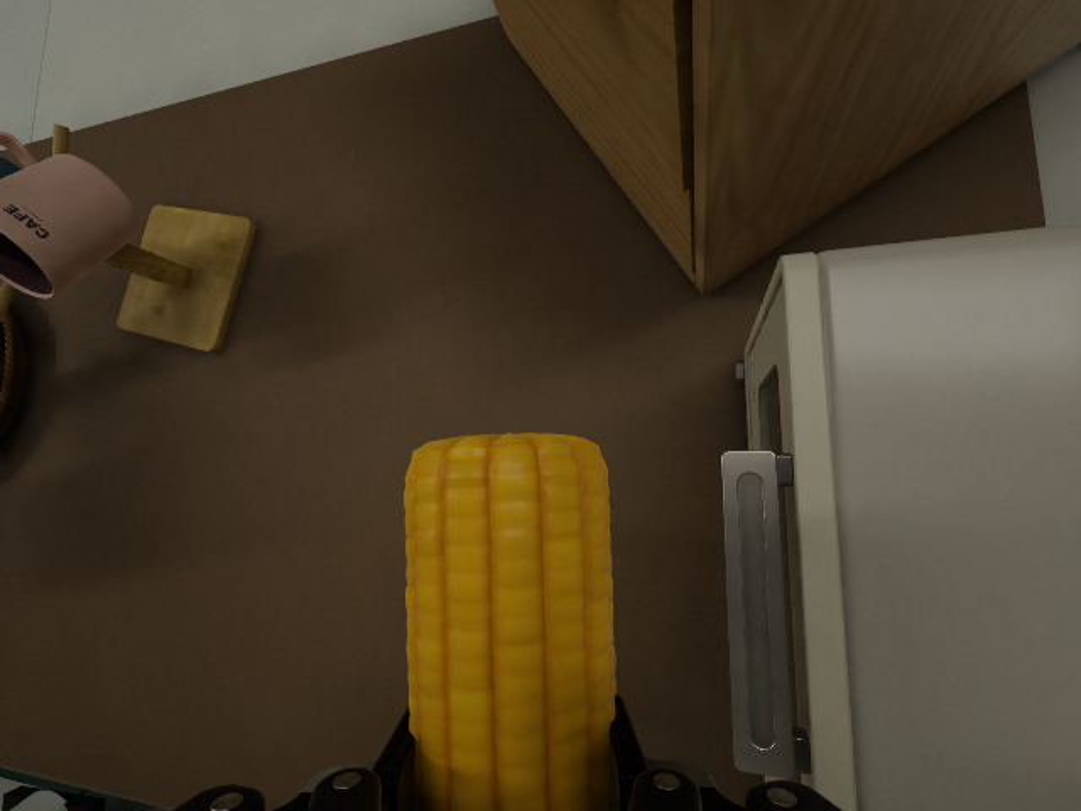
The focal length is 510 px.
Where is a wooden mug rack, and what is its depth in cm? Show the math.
Pixel: (161, 298)
Endpoints: (155, 337), (189, 209)
Size in the image = sqrt((189 - 155)^2 + (337 - 209)^2) = 132 px
Real size ≈ 15.3 cm
Depth = focal length * real size / size in the image = 510 * 15.3 / 132 = 59.1 cm
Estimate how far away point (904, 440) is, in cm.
19.6
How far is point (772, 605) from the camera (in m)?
0.210
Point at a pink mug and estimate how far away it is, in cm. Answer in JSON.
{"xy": [48, 249], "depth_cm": 39.1}
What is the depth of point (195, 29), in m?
0.651
